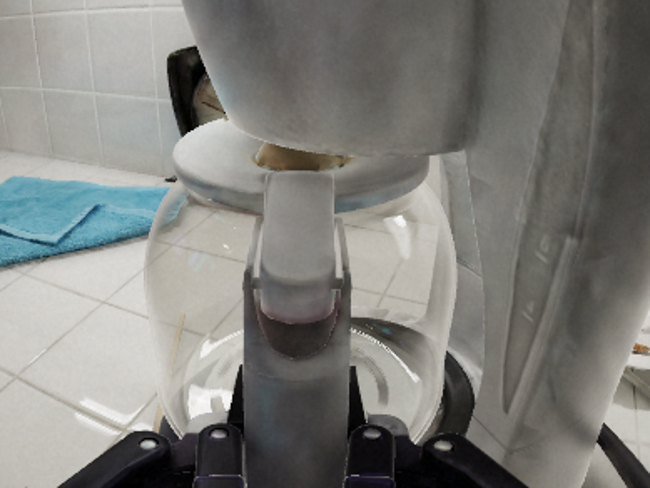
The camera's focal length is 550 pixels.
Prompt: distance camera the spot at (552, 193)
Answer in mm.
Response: around 148 mm

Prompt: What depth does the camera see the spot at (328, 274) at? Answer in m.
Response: around 0.143 m

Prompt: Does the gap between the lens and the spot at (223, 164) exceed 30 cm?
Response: nope

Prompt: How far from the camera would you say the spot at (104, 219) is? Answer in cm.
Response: around 56.9 cm

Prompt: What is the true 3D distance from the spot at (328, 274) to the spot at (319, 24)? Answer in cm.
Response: around 7.0 cm

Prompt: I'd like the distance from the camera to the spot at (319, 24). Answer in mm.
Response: around 147 mm

